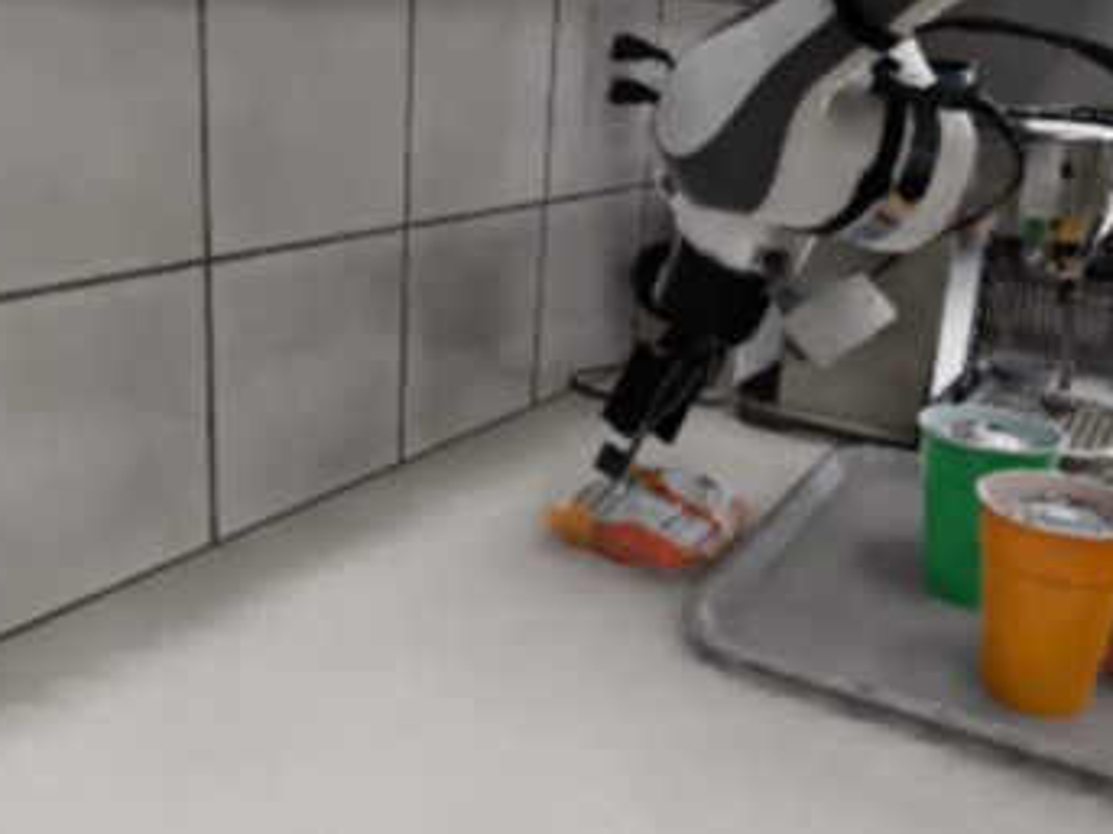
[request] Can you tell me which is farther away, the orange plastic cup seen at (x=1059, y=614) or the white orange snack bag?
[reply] The white orange snack bag
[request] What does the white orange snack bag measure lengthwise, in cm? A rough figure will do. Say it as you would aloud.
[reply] Thirteen centimetres
